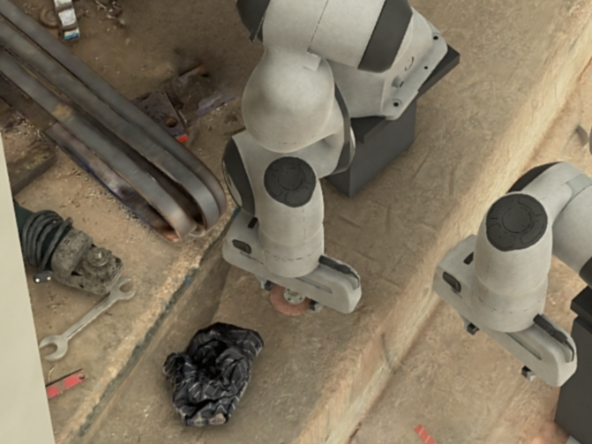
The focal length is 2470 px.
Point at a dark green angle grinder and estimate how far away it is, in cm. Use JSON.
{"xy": [53, 240], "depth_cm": 345.2}
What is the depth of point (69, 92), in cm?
353.8
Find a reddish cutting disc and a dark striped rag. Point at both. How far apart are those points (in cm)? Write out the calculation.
Reddish cutting disc: at (283, 306), depth ≈ 346.4 cm
Dark striped rag: at (202, 371), depth ≈ 344.7 cm
Gap in the image plane ≈ 14.4 cm
Depth gap = 346.4 - 344.7 = 1.7 cm
Total distance = √(gap in the image plane² + depth gap²) = √(14.4² + 1.7²) = 14.5 cm
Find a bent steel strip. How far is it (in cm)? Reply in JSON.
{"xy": [127, 110], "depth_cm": 351.9}
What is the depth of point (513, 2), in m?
3.844
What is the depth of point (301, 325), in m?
3.540
